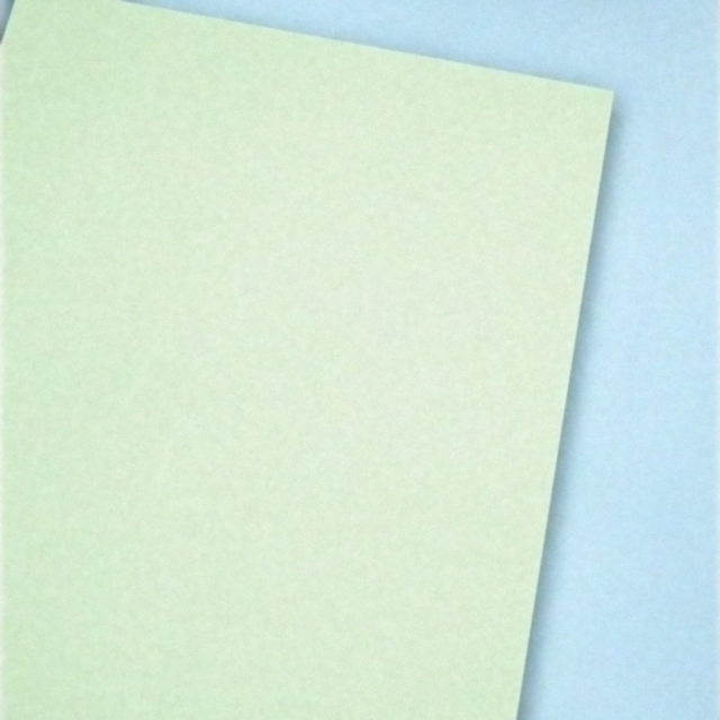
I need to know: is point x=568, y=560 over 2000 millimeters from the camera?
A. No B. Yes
A
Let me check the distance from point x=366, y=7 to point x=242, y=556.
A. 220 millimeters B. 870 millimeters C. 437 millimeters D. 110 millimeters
A
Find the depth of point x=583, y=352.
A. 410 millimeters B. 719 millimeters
B
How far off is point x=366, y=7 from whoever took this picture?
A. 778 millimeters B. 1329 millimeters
A
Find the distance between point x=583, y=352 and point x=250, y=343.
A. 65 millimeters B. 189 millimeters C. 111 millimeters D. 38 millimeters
C
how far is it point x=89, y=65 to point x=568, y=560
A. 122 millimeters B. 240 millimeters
B
